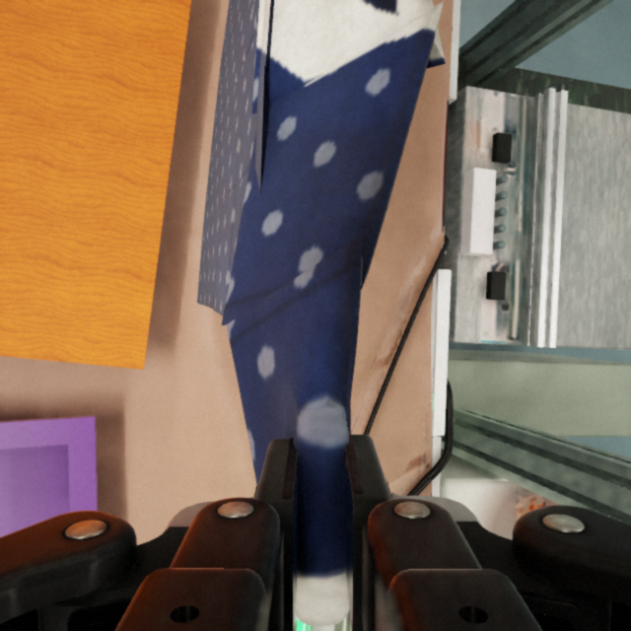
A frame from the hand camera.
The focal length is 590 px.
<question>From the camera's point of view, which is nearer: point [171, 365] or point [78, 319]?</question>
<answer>Point [78, 319]</answer>
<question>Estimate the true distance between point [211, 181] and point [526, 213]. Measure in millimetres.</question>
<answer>459 millimetres</answer>
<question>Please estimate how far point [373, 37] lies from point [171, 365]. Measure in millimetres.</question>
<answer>452 millimetres</answer>
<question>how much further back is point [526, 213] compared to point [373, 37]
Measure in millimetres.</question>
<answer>595 millimetres</answer>
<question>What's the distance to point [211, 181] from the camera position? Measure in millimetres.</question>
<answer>502 millimetres</answer>
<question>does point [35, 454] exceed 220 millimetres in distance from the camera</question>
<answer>Yes</answer>
